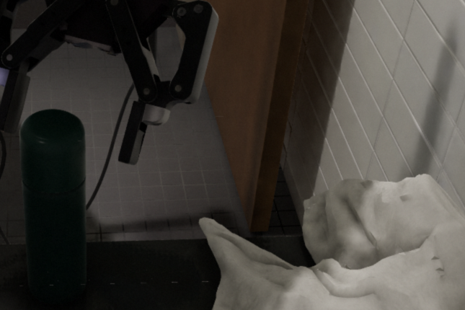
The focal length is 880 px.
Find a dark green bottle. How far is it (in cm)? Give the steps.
Location: (63, 251)
Edge pixels: (25, 241), (85, 240)
Apparent size = sqrt((85 - 25)^2 + (241 - 240)^2) = 60 px
Actual size ≈ 3.8 cm
Depth = focal length * actual size / apparent size = 880 * 3.8 / 60 = 55.7 cm
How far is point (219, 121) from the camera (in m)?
2.230
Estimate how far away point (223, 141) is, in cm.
219.7
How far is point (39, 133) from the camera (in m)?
0.499
